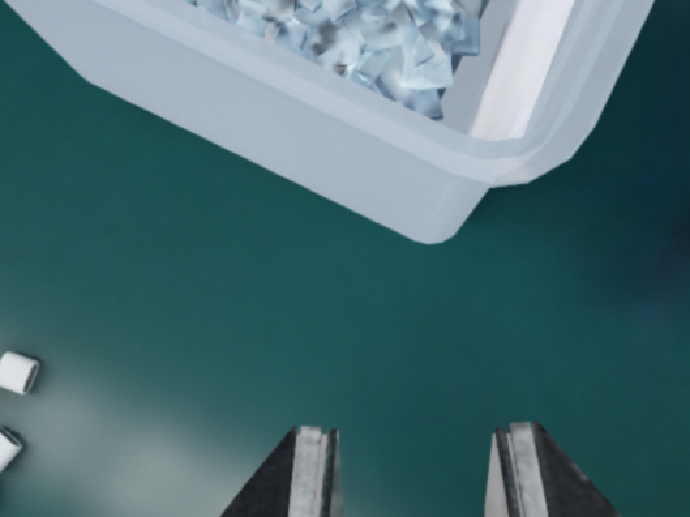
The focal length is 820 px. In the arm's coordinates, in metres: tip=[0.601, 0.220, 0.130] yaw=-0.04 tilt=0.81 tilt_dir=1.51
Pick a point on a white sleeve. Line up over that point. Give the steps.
White sleeve: pixel (16, 371)
Where the gripper would land: (393, 449)
Gap right in the image ~ -0.113 m
Gap up in the image ~ 0.023 m
Image right, in the arm's axes = (cos(yaw), sin(yaw)) = (cos(-0.04), sin(-0.04)) = (0.999, -0.040)
Image up, in the arm's axes = (-sin(yaw), cos(yaw)) = (0.040, 0.999)
Move = gap right * image right + gap up * image up = -0.113 * (0.999, -0.040) + 0.023 * (0.040, 0.999) = (-0.112, 0.027) m
Target = tip + move = (0.601, 0.220) + (-0.112, 0.027) = (0.489, 0.247) m
Distance to move = sqrt((-0.112)**2 + 0.027**2) = 0.115 m
Lined up before the move (within 0.02 m)? 0.115 >= 0.02, so no
